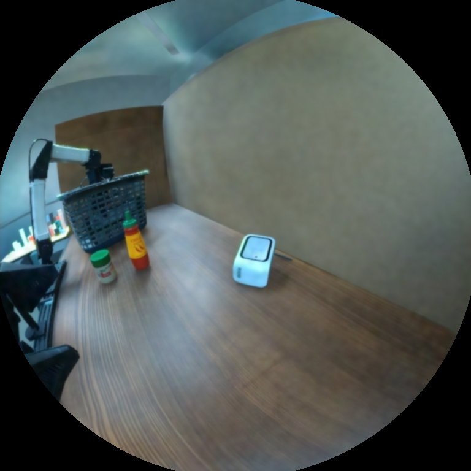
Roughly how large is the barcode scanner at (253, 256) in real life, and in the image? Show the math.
Physical span ≈ 13.6 cm
Edges: (247, 284), (259, 235)
Span in pixels = √((259 - 247)² + (284 - 235)²) = 50 px
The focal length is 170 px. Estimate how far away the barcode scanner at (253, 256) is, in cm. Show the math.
Distance = focal length · physical span / span in pixels = 170 · 13.6 / 50 = 46.2 cm
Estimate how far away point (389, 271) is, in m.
0.29
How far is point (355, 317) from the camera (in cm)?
27.9
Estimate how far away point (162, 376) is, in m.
0.19
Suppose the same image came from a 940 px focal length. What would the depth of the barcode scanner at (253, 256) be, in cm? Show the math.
Distance = focal length · physical span / span in pixels = 940 · 13.6 / 50 = 255.7 cm
